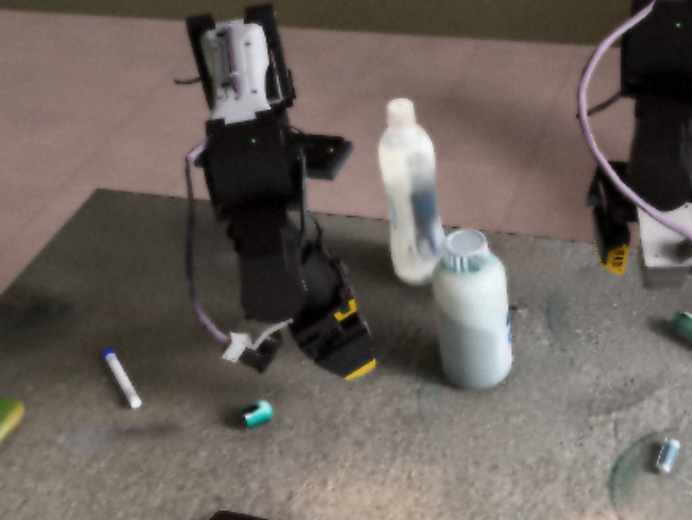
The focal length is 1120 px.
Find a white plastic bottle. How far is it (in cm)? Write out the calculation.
Pixel: (423, 240)
Edges: (389, 207), (436, 201)
Apparent size = √((436 − 389)² + (207 − 201)²) = 47 px
Physical size ≈ 5.4 cm
Depth = focal length × physical size / apparent size = 1120 × 5.4 / 47 = 128.7 cm
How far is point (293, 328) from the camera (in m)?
1.08
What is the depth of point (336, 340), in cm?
107.8
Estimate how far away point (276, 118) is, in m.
1.02
